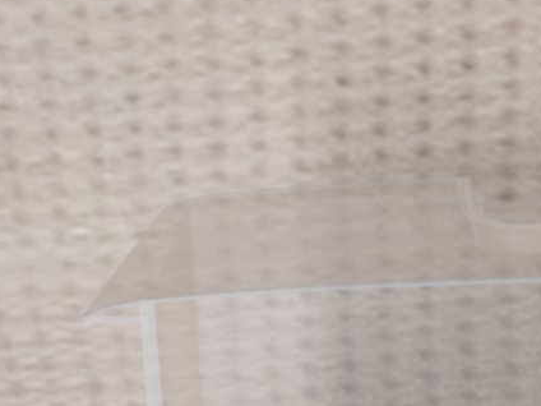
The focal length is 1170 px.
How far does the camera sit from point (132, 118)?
12.67 inches

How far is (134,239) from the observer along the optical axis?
1.097 ft

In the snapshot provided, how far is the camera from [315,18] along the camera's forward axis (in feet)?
1.01

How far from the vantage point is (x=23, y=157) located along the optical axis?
0.33 meters

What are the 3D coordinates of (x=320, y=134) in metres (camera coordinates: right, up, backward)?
(0.014, 0.019, -0.319)

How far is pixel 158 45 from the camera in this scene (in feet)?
1.03

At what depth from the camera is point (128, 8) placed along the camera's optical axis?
1.023 feet

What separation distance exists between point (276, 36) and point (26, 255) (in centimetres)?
9.7

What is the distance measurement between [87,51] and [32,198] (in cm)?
4.6

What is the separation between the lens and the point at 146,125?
1.057 feet

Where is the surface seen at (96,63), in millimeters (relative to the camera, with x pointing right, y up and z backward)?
(-46, 37, -318)

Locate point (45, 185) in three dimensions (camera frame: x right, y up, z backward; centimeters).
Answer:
(-6.2, 0.5, -33.1)

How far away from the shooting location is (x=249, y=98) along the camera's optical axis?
1.041 feet

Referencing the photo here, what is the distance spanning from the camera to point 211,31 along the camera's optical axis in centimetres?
31.2
